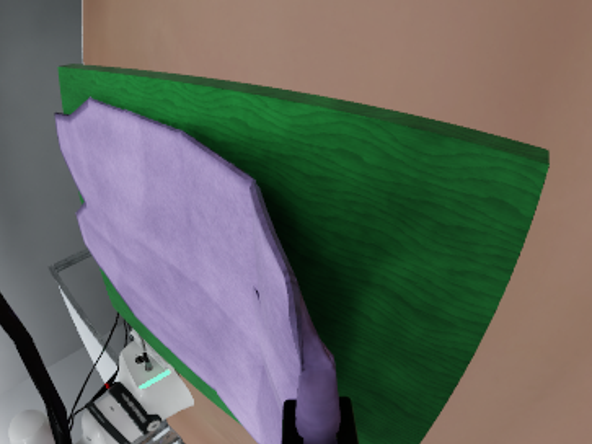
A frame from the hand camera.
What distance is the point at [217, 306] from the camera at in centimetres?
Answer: around 25.2 cm
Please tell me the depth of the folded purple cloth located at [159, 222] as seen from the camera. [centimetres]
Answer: around 27.0 cm
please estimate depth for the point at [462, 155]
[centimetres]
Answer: around 11.7 cm
